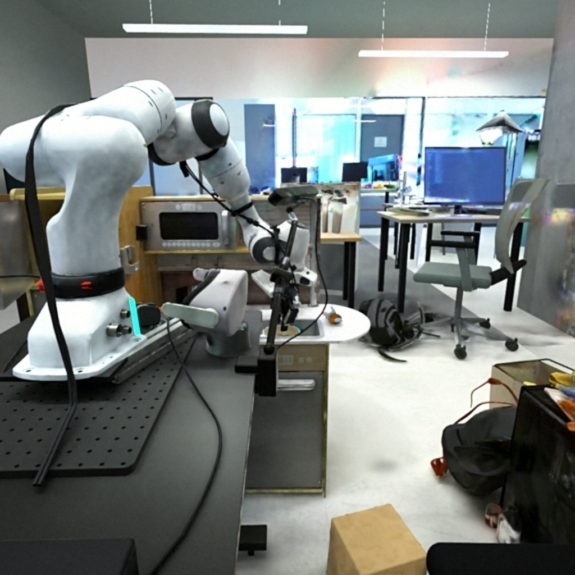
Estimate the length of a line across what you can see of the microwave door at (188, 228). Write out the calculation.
True size ≈ 16.3 cm
Edges: (188, 201), (188, 250)
Size in pixels = 250 - 201 = 49 px
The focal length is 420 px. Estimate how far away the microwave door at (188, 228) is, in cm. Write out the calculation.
Depth = focal length · true size / size in pixels = 420 · 16.3 / 49 = 139.7 cm
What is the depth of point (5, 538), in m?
0.414
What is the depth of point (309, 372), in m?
1.299
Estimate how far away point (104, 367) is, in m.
0.652
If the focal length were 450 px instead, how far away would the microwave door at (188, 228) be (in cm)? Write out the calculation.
Depth = focal length · true size / size in pixels = 450 · 16.3 / 49 = 149.7 cm
